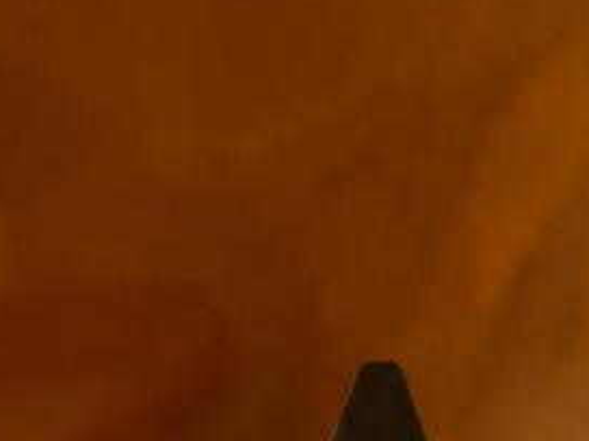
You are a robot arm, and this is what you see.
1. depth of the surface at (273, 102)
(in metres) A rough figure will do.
0.11 metres
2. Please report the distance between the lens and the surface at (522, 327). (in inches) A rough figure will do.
6 inches
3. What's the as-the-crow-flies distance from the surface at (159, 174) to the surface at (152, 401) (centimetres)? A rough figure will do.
3 centimetres
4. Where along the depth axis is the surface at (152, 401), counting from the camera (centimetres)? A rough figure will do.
10 centimetres
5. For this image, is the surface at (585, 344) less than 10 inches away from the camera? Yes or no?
Yes
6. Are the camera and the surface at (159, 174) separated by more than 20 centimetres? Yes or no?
No
